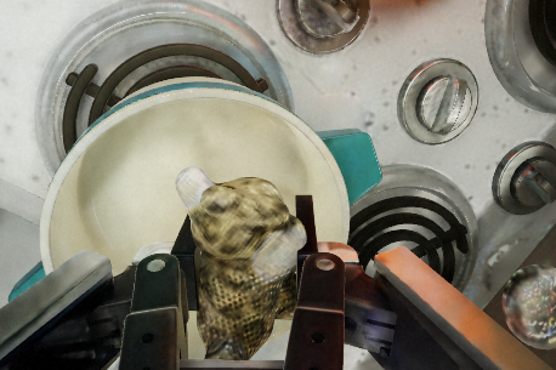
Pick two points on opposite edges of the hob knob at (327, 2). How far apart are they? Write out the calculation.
Actual size ≈ 3.5 cm
Edges: (294, 2), (359, 2)
Size in pixels = 359 - 294 = 65 px
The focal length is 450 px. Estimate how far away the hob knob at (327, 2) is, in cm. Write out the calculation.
Distance from the camera = focal length * actual size / size in pixels = 450 * 3.5 / 65 = 24.2 cm
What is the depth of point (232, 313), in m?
0.13
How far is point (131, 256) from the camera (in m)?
0.24
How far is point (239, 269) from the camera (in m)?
0.13
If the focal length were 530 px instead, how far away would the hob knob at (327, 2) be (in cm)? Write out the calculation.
Distance from the camera = focal length * actual size / size in pixels = 530 * 3.5 / 65 = 28.5 cm
